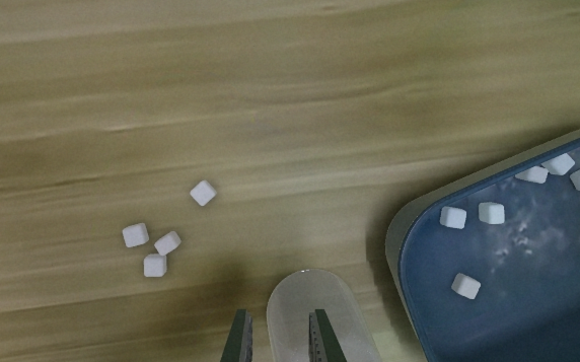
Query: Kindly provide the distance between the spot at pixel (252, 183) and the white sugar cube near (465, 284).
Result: 199 millimeters.
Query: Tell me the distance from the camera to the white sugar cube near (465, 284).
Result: 284 millimeters.
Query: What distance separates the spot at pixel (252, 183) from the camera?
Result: 275 millimeters.
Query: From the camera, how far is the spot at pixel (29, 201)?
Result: 259 millimeters.
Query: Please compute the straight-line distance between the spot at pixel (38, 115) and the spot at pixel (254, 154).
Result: 182 millimeters.
